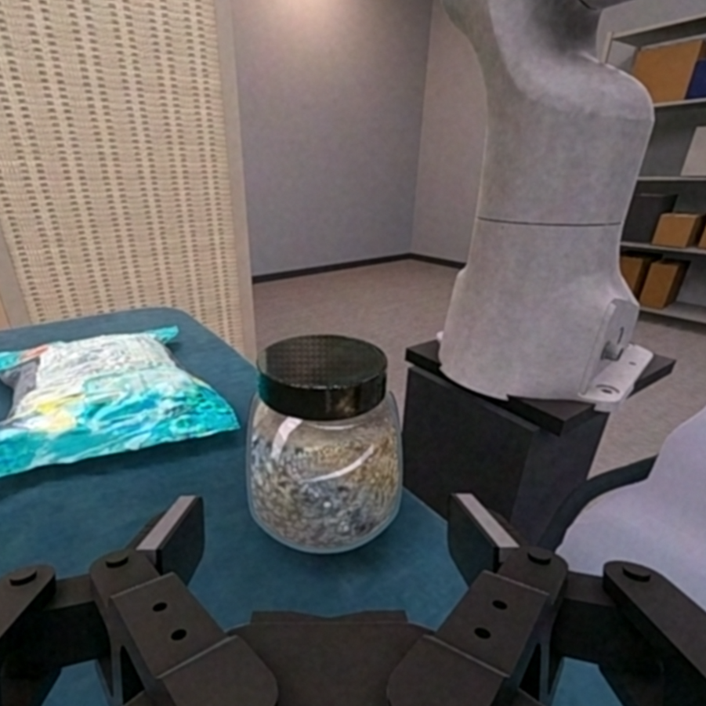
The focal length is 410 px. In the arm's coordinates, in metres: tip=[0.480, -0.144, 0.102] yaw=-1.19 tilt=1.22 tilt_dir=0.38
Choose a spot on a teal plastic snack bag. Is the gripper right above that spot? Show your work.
Teal plastic snack bag: at (105, 409)
Where the gripper would land: (324, 634)
Error right in the picture ≈ -0.151 m
Error up in the picture ≈ 0.134 m
Picture right, in the arm's axes = (cos(yaw), sin(yaw)) = (cos(-1.19), sin(-1.19)) = (0.372, -0.928)
Picture up, in the arm's axes = (-sin(yaw), cos(yaw)) = (0.928, 0.372)
Move = error right × picture right + error up × picture up = -0.151 × (0.372, -0.928) + 0.134 × (0.928, 0.372) = (0.068, 0.190) m
Target = tip + move = (0.480, -0.144) + (0.068, 0.190) = (0.548, 0.046) m
Distance to move = √(0.068² + 0.190²) = 0.202 m
Lined up (within 0.02 m)? 0.202 ≥ 0.02, so no
